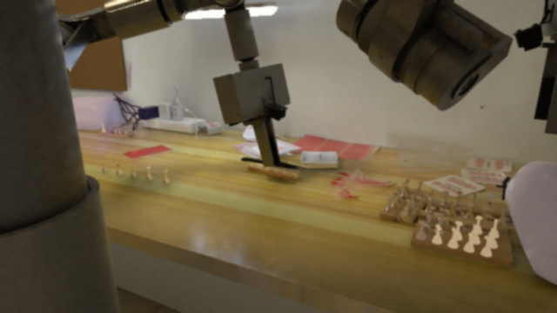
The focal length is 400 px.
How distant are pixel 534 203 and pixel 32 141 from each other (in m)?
0.500

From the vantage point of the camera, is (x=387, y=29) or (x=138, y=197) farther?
(x=138, y=197)

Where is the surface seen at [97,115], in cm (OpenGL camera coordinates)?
(-53.6, 12.2, -118.3)

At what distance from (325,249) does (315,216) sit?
0.325 feet

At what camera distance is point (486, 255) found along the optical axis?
46.6 centimetres

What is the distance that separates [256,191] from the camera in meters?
0.699

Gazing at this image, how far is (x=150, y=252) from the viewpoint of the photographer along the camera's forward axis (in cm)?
55.1

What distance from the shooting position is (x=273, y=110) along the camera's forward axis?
0.732 meters

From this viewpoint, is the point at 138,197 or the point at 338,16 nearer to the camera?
the point at 338,16

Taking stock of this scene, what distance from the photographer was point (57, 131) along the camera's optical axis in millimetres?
303

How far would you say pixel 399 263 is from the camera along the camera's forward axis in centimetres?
47.3

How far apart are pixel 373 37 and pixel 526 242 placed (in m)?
0.290

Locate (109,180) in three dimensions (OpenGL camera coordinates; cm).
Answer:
(-32.6, -4.6, -77.1)

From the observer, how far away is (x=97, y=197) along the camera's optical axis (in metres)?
0.345

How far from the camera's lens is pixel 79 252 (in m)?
0.317

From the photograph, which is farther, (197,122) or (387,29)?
(197,122)

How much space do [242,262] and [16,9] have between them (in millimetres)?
339
